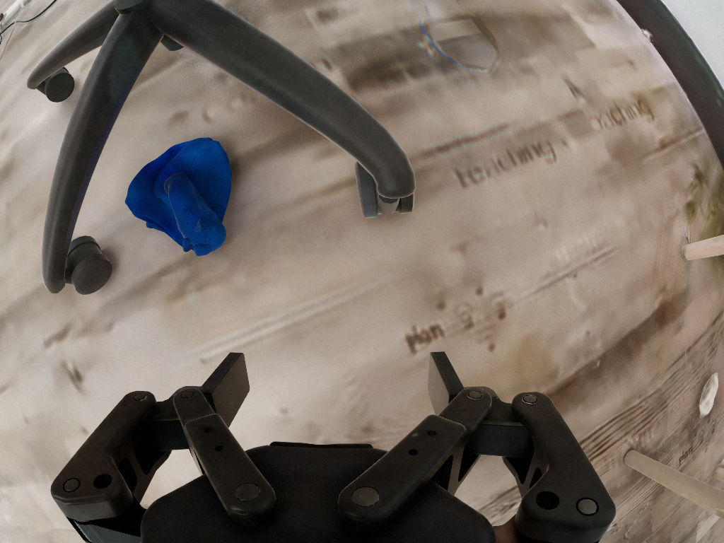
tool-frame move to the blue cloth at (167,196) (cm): left: 19.8; up: 9.0; forward: 17.5
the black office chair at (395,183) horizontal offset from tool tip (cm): right: 3.9
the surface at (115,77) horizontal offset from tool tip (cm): left: 23.1
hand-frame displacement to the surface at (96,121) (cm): left: 25.1; up: 17.2; forward: 11.3
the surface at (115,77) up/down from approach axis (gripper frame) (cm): up: 21.6
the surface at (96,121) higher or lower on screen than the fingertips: higher
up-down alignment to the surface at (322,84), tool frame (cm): up: 17.5
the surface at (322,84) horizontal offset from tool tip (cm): left: 2.0
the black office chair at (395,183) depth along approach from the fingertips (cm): 12.6
